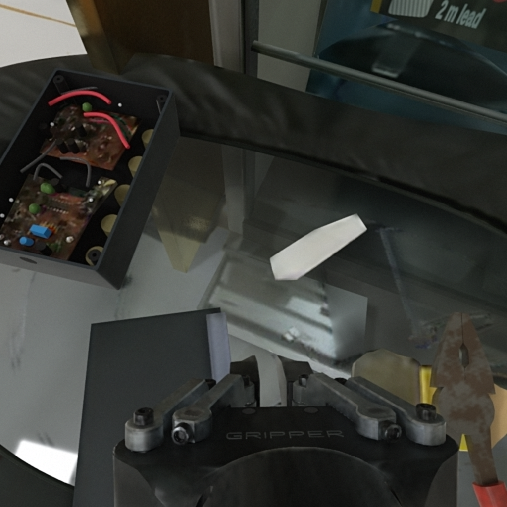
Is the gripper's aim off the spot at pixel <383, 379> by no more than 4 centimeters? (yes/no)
No.
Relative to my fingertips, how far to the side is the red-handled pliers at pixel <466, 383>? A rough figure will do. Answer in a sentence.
The left-right offset of the red-handled pliers with respect to the end effector is 11 centimeters right.
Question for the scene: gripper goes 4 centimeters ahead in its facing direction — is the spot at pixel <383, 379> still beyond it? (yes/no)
No.
